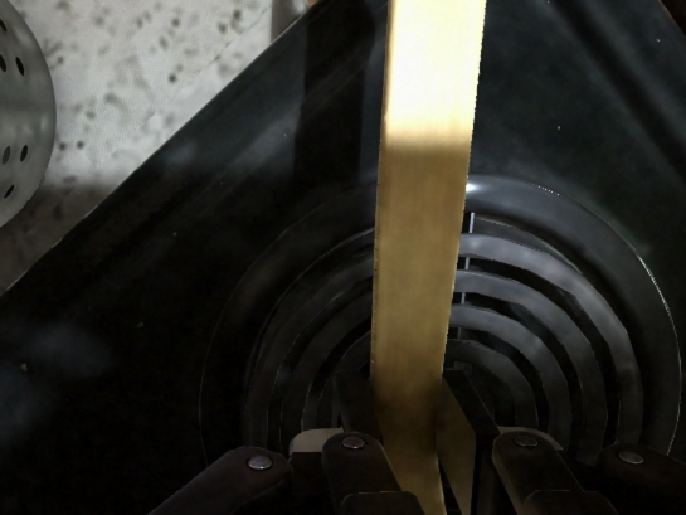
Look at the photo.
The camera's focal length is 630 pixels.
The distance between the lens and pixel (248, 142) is 210 millimeters.
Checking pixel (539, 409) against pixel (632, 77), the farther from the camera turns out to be pixel (539, 409).
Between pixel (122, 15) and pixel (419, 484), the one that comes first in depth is pixel (419, 484).
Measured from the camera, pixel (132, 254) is 216 millimeters away.
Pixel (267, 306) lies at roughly 228 millimeters from the camera.
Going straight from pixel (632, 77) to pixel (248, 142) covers 134 millimeters.
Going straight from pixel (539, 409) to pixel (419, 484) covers 132 millimeters.
